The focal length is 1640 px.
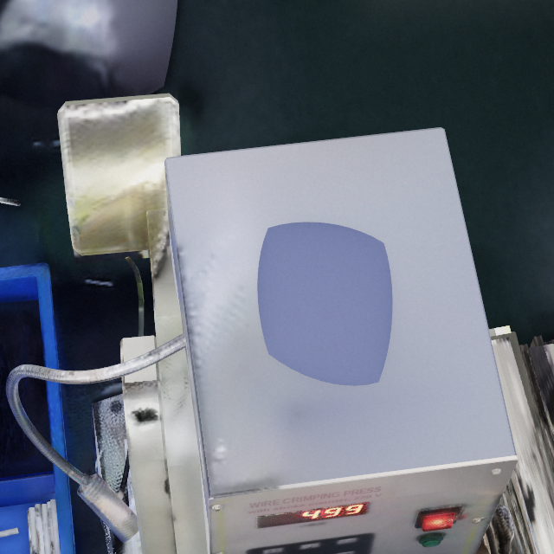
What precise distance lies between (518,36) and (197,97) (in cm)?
32.2

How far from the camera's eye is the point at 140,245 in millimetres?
1201

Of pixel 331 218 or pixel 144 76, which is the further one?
pixel 144 76

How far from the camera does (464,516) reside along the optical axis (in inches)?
40.58

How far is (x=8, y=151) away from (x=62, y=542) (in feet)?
1.397

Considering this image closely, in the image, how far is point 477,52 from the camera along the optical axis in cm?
160.5

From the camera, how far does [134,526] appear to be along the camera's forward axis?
1239 millimetres

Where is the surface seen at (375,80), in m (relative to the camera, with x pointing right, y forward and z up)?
(0.095, 1.587, 0.189)

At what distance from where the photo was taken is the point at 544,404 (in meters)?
1.373

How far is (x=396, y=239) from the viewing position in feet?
3.311

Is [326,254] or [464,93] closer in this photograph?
[326,254]

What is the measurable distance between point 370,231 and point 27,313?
49.0 cm

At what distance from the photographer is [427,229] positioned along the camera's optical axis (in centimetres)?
101.3

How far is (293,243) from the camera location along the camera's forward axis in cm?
100.2

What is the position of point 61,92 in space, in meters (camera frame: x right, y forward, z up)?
(-0.204, 1.555, 0.175)

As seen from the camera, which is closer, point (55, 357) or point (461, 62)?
point (55, 357)
